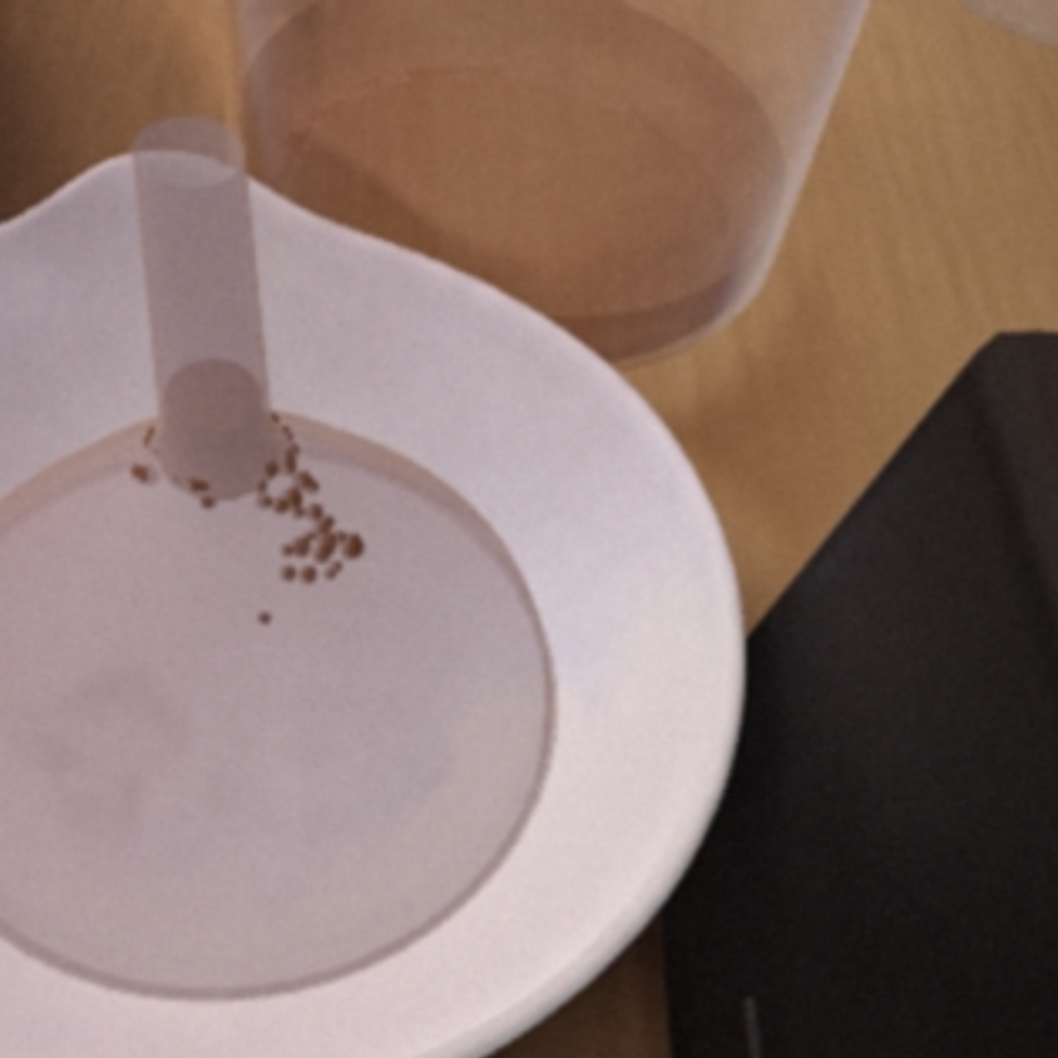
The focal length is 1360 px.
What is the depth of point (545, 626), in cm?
17.9
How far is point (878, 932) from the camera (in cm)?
12.5
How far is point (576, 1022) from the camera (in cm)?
16.7
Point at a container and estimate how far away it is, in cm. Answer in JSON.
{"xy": [112, 649], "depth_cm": 12.8}
